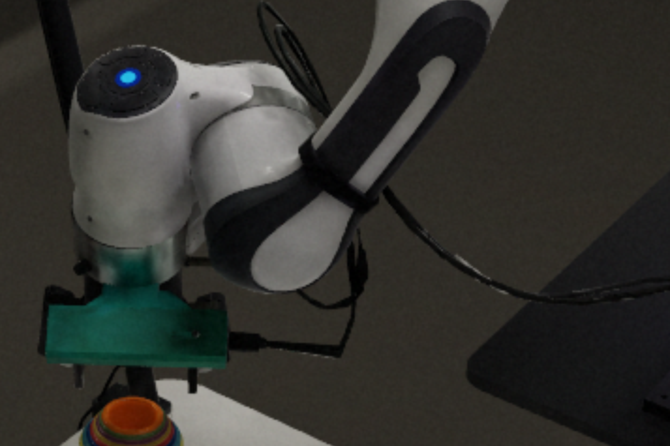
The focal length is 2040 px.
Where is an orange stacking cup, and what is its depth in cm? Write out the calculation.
Position in the image: (115, 416)
Opposite edges: (101, 416), (162, 416)
Span in the image = 162 - 101 = 61 px
True span ≈ 5.0 cm
Depth = focal length * true span / span in the image = 2040 * 5.0 / 61 = 167.2 cm
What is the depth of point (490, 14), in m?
1.340
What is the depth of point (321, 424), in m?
2.804
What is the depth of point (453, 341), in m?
2.992
